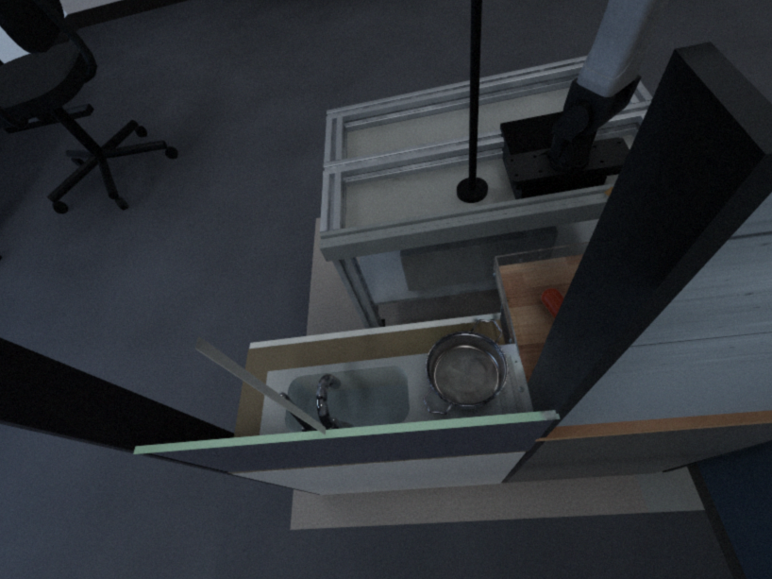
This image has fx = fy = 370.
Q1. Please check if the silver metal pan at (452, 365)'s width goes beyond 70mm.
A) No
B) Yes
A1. B) Yes

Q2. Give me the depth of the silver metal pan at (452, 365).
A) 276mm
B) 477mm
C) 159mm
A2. B) 477mm

